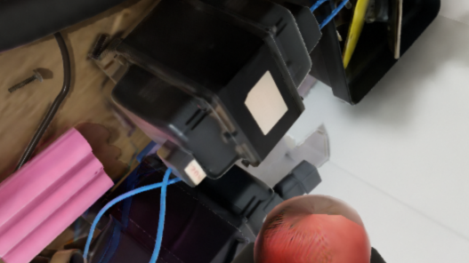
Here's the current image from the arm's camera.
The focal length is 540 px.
Input: Grasp planning: width of the black transformer near (207, 63)?
Output: Best guess: 14.5 centimeters.
Input: Compute the depth of the short red screwdriver near (331, 236) in camera coordinates.
Output: It's 9.2 centimeters away.
Input: What's the range from the camera to the black transformer near (207, 63)?
Output: It's roughly 38.4 centimeters from the lens.
